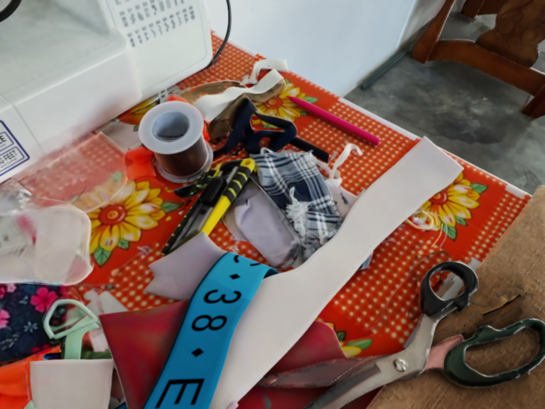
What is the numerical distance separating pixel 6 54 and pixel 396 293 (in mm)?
409

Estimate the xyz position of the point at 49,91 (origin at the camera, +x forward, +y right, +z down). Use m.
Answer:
(0.321, -0.197, -0.100)

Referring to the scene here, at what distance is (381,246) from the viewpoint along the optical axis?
0.347m

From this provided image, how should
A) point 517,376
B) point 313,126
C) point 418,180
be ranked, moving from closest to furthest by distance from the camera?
point 517,376
point 418,180
point 313,126

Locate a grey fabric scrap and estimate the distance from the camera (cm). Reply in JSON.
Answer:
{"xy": [248, 218], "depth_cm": 34.5}

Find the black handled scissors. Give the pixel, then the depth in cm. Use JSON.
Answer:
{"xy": [409, 361], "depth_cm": 26.4}

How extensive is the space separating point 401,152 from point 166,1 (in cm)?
30.0

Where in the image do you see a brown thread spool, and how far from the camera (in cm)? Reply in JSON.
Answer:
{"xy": [182, 139], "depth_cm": 32.9}

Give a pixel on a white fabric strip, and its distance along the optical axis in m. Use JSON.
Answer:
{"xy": [299, 292], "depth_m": 0.282}

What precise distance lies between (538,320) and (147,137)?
359 mm

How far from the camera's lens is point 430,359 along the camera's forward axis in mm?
268

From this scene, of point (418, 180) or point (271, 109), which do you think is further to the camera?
point (271, 109)

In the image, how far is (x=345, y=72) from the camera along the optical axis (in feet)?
4.999

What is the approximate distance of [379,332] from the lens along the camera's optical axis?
0.302 m

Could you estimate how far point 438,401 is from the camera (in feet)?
0.848

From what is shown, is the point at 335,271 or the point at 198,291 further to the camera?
the point at 335,271

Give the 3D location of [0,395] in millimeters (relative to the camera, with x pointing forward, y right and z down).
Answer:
(242, -180, 127)

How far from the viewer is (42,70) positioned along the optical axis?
31.8 centimetres

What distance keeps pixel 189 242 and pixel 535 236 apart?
1.044ft

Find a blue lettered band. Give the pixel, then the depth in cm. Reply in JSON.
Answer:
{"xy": [190, 387], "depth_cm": 22.8}

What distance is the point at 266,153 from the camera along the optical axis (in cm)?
38.4

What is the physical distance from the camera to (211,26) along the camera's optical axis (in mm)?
789
